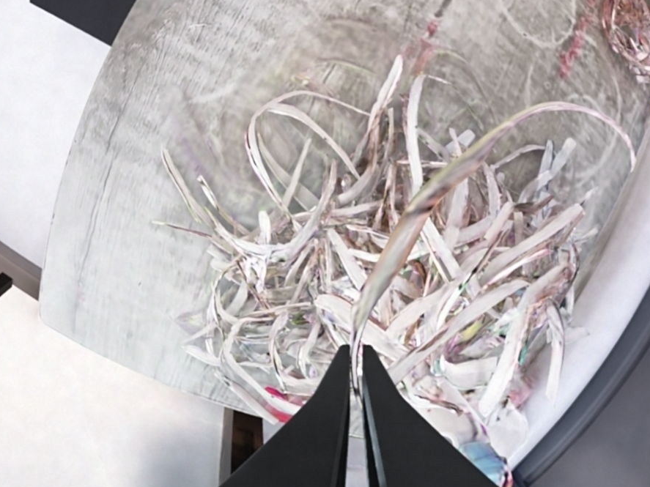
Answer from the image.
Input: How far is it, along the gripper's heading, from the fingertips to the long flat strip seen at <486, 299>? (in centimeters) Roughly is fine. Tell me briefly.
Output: About 5 centimetres along the axis.
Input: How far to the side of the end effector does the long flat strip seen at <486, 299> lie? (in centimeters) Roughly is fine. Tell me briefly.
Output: Something like 7 centimetres right.
